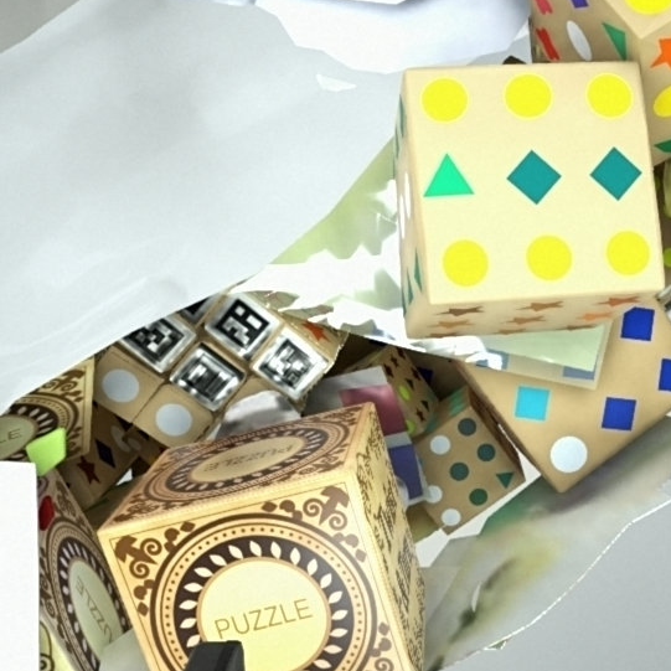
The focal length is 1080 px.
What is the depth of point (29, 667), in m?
0.24
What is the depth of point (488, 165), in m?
0.25
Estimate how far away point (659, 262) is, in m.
0.25
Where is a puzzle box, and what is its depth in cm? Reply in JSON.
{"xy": [323, 537], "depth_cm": 23.7}
